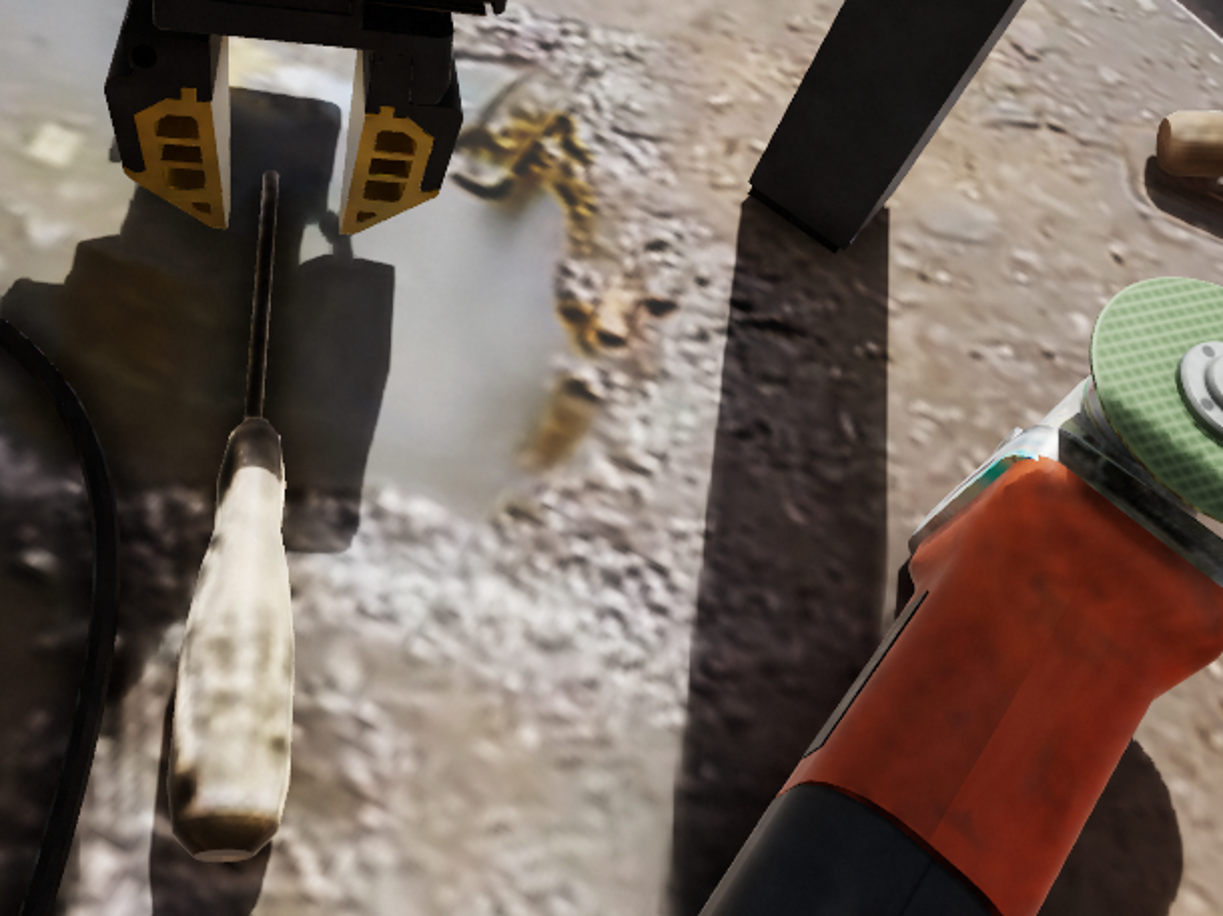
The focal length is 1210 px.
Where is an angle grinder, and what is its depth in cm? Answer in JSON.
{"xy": [1099, 522], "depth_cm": 29.6}
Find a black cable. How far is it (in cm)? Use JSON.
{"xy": [73, 760], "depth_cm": 27.1}
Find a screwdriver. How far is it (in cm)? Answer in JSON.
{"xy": [247, 664], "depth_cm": 27.5}
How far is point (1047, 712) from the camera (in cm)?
27.3
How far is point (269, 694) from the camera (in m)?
0.274
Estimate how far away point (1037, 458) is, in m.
0.305
